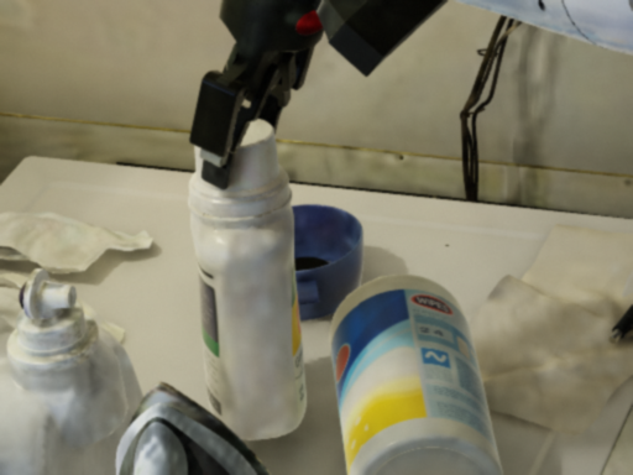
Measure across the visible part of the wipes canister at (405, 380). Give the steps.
Actual span ≈ 10.5 cm
Edge pixels: (336, 390), (479, 370)
Span in pixels = √((479 - 336)² + (390 - 370)²) = 144 px
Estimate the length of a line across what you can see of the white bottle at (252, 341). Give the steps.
Actual span ≈ 17.0 cm
Edge pixels: (241, 217), (261, 439)
Span in pixels = √((261 - 241)² + (439 - 217)²) = 223 px
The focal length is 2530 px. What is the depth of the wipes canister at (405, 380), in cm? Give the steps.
Depth = focal length × actual span / span in pixels = 2530 × 10.5 / 144 = 184.5 cm
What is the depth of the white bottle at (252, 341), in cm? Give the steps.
Depth = focal length × actual span / span in pixels = 2530 × 17.0 / 223 = 192.9 cm
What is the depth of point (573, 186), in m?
2.275
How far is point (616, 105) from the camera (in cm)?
222.3
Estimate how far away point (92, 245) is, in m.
2.158
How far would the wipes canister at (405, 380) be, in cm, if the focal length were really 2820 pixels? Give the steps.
Depth = focal length × actual span / span in pixels = 2820 × 10.5 / 144 = 205.6 cm
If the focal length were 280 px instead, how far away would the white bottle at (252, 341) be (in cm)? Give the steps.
Depth = focal length × actual span / span in pixels = 280 × 17.0 / 223 = 21.3 cm
